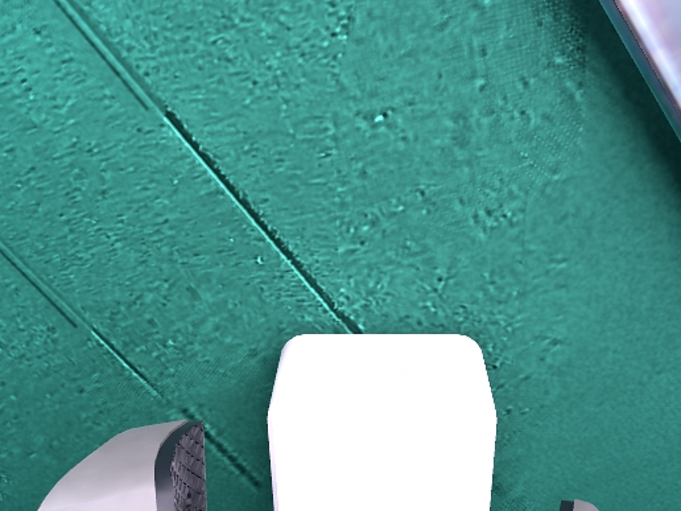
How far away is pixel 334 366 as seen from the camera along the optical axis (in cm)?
16.3

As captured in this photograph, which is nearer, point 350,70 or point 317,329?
point 350,70

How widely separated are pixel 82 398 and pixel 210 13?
10.0 centimetres

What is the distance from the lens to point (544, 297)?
17.1cm

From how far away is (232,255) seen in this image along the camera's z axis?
17.0 cm

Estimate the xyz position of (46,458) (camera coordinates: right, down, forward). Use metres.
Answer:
(-0.076, 0.053, 0.197)

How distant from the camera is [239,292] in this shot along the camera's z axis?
0.17m

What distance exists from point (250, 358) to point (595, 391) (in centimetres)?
8.5

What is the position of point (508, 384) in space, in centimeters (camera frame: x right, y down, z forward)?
(4.1, 3.2, 18.1)

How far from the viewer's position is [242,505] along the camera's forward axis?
0.20 m

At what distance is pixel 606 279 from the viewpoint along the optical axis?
0.17 metres

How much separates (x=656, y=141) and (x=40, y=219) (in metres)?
0.14

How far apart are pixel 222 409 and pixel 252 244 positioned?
4.6 cm

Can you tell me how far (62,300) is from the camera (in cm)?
17.7

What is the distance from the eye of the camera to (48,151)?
0.16 metres

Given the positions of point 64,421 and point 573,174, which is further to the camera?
point 64,421
